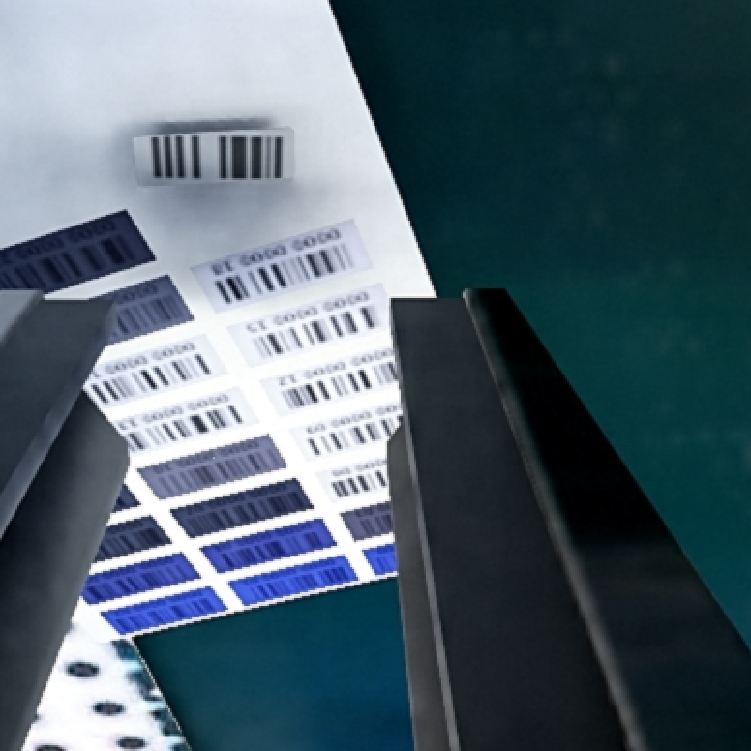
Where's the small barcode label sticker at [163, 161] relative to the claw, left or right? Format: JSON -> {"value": "left"}
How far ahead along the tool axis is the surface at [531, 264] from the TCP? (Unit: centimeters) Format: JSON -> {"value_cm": 2.9}
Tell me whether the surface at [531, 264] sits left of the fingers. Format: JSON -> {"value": false}
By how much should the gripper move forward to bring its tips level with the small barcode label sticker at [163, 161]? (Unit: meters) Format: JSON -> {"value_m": 0.016}
